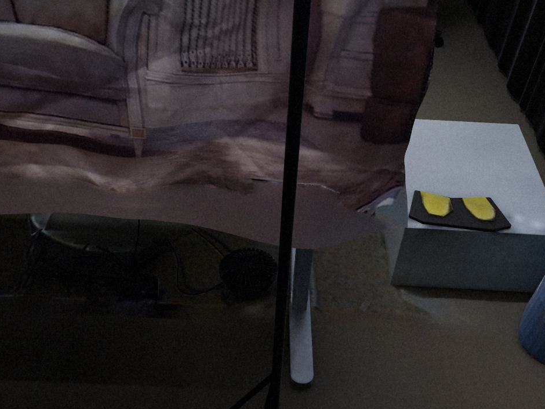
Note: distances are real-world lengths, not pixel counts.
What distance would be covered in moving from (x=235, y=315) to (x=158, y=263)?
37.1 centimetres

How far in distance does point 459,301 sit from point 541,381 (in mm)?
366

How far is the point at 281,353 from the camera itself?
1.417 meters

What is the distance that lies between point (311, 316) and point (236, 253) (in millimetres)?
351

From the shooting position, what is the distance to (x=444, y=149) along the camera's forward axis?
2276mm

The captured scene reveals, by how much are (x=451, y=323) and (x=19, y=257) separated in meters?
1.571

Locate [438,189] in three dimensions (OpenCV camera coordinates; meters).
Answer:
(0.583, -0.051, 2.107)

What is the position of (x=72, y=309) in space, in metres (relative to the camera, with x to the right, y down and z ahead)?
(-0.686, 0.359, 2.053)

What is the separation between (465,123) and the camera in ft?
7.877

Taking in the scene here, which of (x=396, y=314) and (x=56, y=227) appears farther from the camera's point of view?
(x=56, y=227)

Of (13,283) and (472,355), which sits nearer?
(472,355)

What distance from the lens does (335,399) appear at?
183.9 cm

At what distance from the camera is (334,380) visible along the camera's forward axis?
188.7 cm

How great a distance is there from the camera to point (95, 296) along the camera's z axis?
209.6 cm

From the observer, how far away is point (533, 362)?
1.955 meters

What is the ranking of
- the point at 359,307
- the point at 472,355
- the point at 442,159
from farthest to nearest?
the point at 442,159
the point at 359,307
the point at 472,355

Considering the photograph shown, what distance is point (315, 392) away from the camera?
1.855 meters
